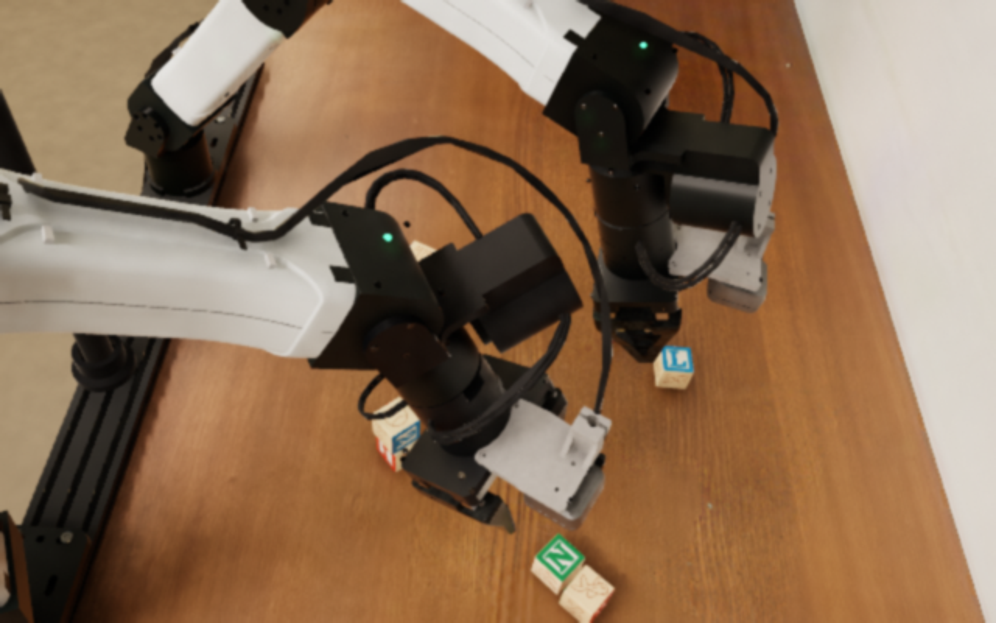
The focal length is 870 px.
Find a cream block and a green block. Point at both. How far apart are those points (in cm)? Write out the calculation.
Cream block: pixel (589, 583), depth: about 69.2 cm
Green block: pixel (547, 566), depth: about 69.8 cm
Gap across the image: about 3.5 cm
Depth gap = 69.8 - 69.2 = 0.6 cm
Distance = sqrt(gap across the image^2 + depth gap^2) = sqrt(3.5^2 + 0.6^2) = 3.6 cm
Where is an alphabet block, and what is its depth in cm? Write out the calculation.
Location: (669, 359)
Edges: (673, 345), (673, 387)
Size in the image = 387 - 345 = 42 px
Real size: about 4.1 cm
Distance = focal length * real size / size in the image = 870 * 4.1 / 42 = 84.9 cm
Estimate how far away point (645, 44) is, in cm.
56.2
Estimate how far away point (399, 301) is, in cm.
43.0
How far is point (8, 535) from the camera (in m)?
0.53
